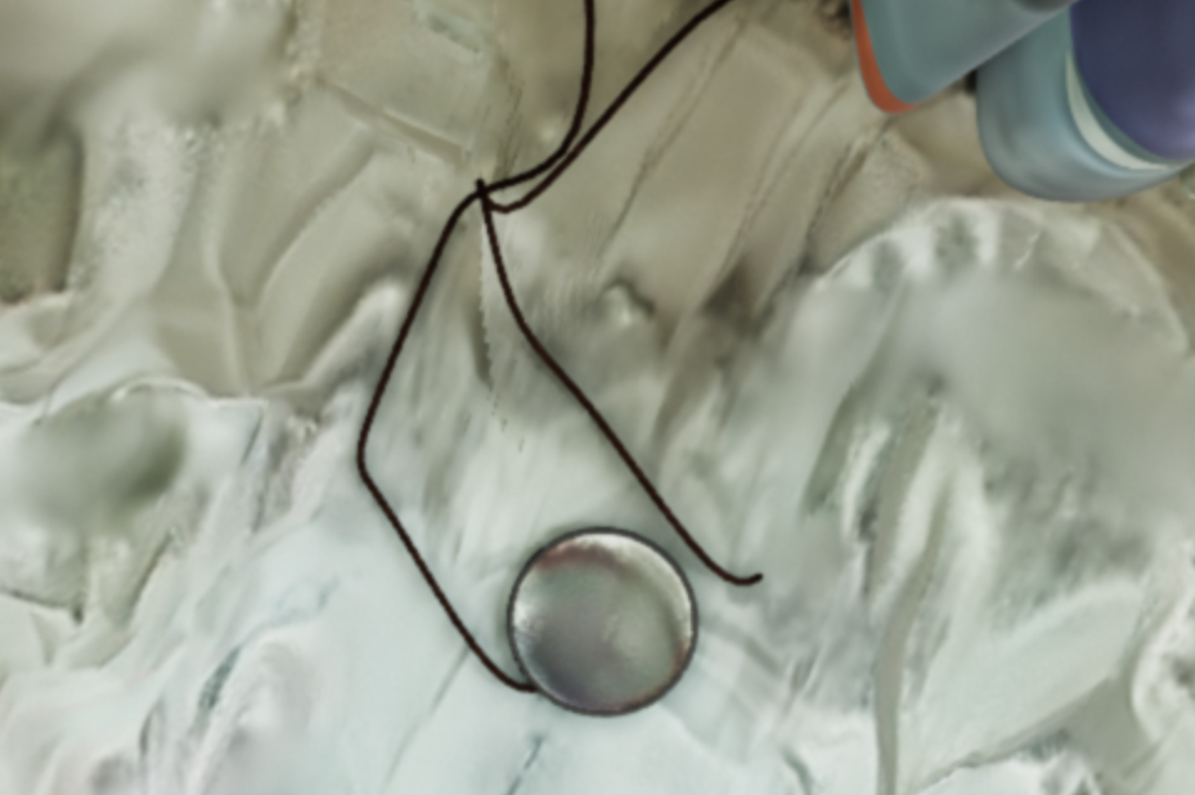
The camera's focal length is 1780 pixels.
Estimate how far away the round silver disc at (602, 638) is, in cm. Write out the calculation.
True size ≈ 9.8 cm
Opposite edges: (602, 526), (602, 717)
Size in pixels = 717 − 526 = 191 px
Depth = focal length × true size ÷ size in pixels = 1780 × 9.8 ÷ 191 = 91.3 cm
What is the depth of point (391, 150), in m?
0.906
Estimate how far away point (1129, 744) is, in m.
0.876
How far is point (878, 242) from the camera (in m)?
0.896
